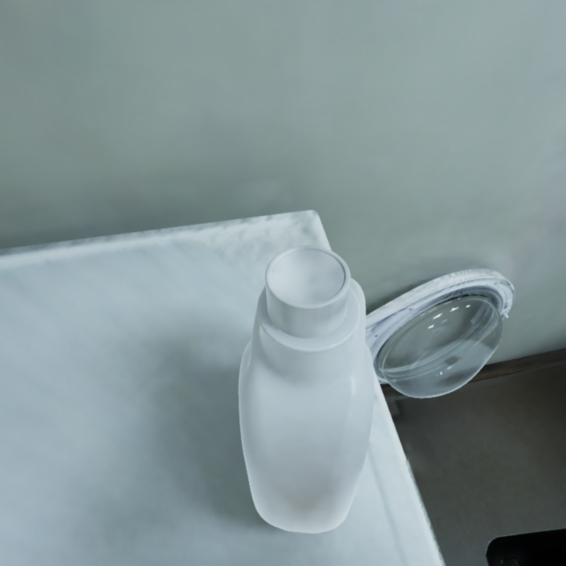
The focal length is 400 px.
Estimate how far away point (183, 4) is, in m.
0.561
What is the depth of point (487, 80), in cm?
74.0
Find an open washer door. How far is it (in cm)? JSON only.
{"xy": [458, 326], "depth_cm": 104.1}
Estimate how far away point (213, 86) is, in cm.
64.8
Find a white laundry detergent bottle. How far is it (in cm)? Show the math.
Location: (325, 404)
Endpoints: (238, 405), (373, 405)
Span in the image = 373 - 238 = 135 px
Real span ~ 8.5 cm
Depth = focal length * real span / span in the image = 400 * 8.5 / 135 = 25.2 cm
